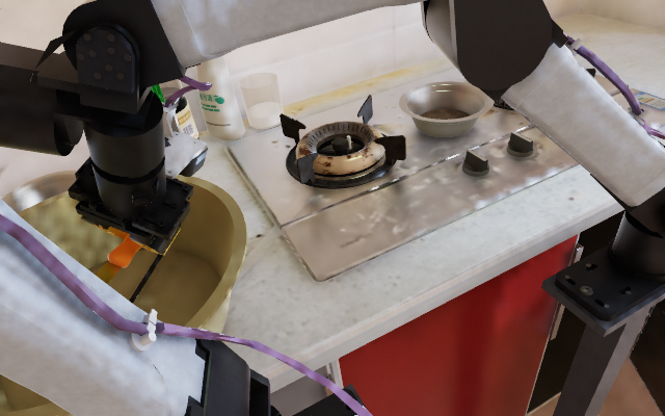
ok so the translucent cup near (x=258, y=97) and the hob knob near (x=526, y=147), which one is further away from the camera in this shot the translucent cup
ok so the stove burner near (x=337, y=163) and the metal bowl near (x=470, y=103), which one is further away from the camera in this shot the metal bowl
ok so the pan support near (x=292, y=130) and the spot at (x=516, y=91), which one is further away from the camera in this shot the pan support near (x=292, y=130)
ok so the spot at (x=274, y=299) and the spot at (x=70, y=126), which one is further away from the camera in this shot the spot at (x=274, y=299)
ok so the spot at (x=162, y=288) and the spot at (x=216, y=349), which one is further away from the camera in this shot the spot at (x=162, y=288)
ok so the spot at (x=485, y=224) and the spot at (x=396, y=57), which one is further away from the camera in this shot the spot at (x=396, y=57)
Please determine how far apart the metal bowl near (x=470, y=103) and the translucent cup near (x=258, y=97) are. 39.4 cm
